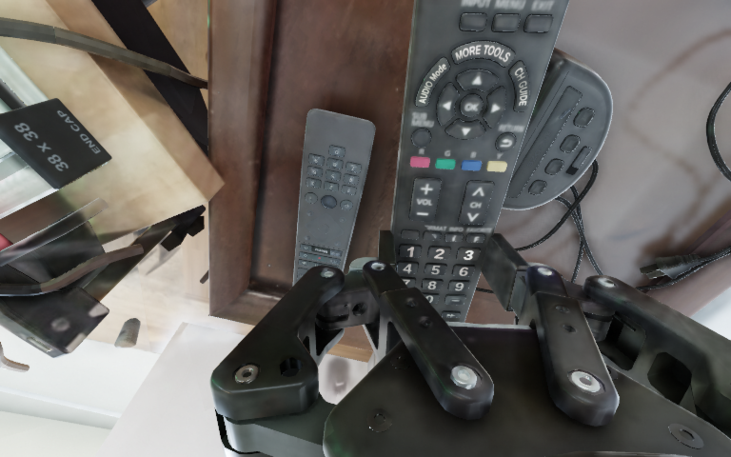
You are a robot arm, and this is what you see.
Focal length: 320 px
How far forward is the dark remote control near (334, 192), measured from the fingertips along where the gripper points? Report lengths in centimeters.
Approximately 7.6 centimeters.
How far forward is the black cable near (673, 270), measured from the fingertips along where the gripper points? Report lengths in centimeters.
Approximately 9.4 centimeters.
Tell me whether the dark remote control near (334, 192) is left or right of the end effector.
Left.
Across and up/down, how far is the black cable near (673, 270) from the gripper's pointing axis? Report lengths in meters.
0.220 meters right, then 0.063 meters down.
